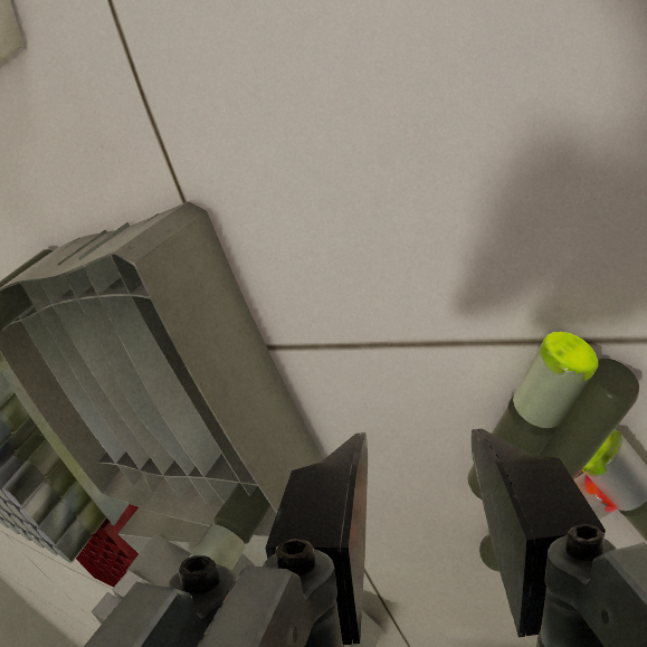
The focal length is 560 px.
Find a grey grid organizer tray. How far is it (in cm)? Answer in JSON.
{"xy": [144, 312], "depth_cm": 19.7}
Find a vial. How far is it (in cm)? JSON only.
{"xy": [559, 362], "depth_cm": 16.4}
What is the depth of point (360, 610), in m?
0.087
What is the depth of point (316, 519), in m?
0.084
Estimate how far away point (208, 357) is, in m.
0.195
